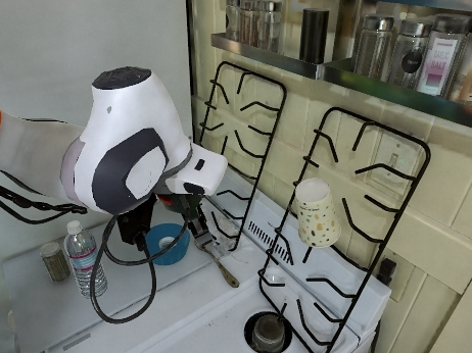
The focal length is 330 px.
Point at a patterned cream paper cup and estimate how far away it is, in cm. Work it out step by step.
Position in the image: (316, 210)
Opposite edges: (315, 177), (321, 247)
Size in pixels = √((321 − 315)² + (247 − 177)²) = 70 px
True size ≈ 12.9 cm
Depth = focal length × true size ÷ size in pixels = 330 × 12.9 ÷ 70 = 60.8 cm
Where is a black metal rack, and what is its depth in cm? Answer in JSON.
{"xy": [382, 206], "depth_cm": 53.0}
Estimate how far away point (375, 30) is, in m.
0.469
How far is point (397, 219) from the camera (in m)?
0.538
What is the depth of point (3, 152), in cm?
36.1
